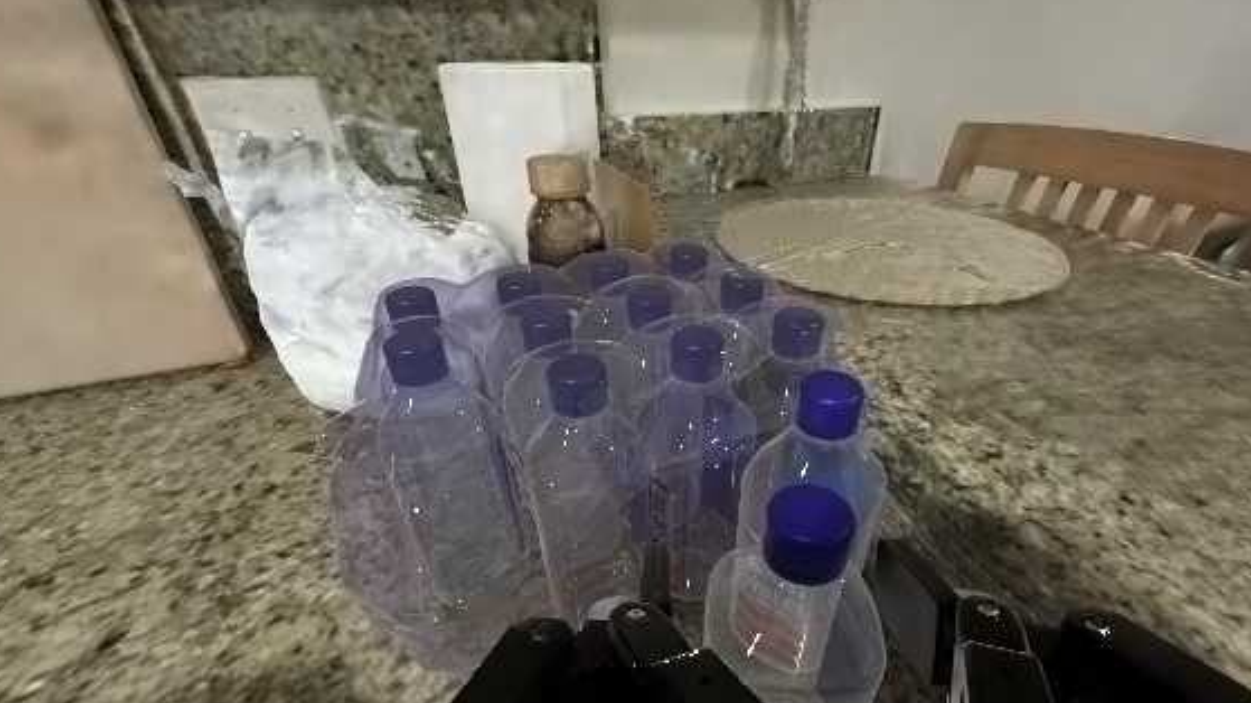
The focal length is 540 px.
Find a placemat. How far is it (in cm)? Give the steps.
Pixel: (896, 247)
Edges: (716, 235), (1069, 270)
Span in pixels = sqrt((1069 - 716)**2 + (270 - 235)**2) = 355 px
Real span ~ 35.5 cm
Depth = focal length * real span / span in pixels = 540 * 35.5 / 355 = 54.0 cm
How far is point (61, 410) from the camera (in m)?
0.533
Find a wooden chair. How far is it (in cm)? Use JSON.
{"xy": [1245, 177], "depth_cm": 59.4}
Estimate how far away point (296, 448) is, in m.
0.487
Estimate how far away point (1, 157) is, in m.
0.474
